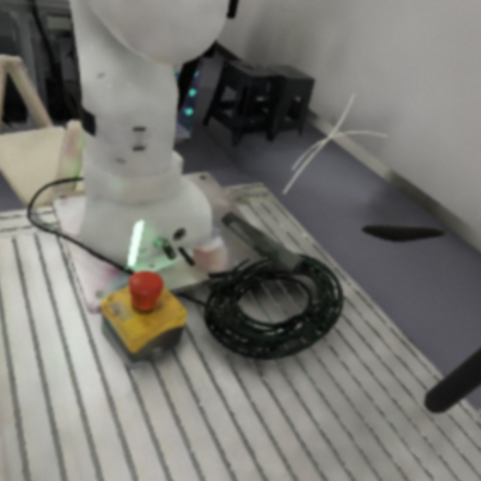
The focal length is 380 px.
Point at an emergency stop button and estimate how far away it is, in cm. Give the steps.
Pixel: (137, 324)
Edge pixels: (109, 344), (173, 295)
Size in pixels = sqrt((173 - 109)**2 + (344 - 295)**2) = 81 px
Actual size ~ 9.6 cm
Depth = focal length * actual size / size in pixels = 380 * 9.6 / 81 = 45.0 cm
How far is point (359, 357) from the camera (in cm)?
53.2
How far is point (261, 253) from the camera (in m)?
0.60
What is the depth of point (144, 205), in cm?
48.9
